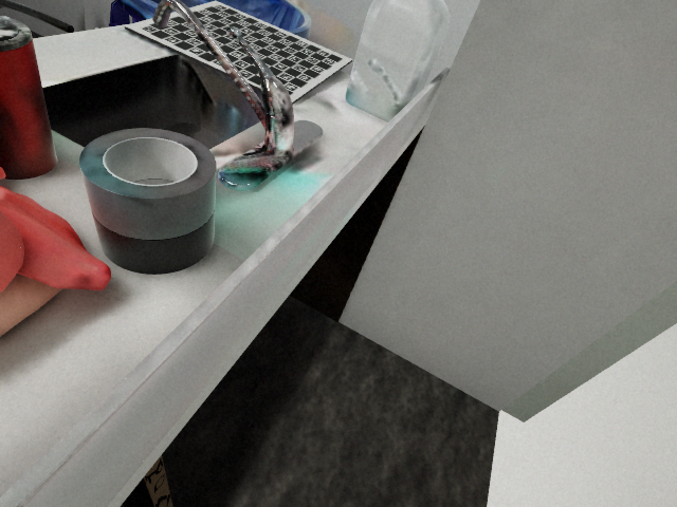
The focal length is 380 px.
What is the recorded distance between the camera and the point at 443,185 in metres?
0.969

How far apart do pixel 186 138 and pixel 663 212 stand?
3.080 feet

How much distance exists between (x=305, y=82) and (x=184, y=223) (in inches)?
21.71

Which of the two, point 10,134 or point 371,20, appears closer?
point 10,134

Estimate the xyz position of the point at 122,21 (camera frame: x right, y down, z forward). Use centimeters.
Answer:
(-64.2, -68.9, 111.7)

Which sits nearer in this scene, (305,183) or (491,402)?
(305,183)

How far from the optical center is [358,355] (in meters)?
1.391

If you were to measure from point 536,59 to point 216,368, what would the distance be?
0.805 m

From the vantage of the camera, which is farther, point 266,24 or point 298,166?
point 266,24

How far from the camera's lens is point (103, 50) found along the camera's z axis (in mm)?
694

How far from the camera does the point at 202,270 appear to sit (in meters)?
0.403

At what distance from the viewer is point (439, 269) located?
112.7 cm

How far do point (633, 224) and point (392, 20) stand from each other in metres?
0.677

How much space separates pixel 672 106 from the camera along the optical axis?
69.4cm

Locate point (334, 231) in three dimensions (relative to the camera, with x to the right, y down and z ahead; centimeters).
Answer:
(-0.5, -3.0, 51.5)

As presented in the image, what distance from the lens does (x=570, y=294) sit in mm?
992

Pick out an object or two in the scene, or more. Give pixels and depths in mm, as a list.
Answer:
- tape roll (124, 149): 367 mm

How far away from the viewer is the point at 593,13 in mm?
667
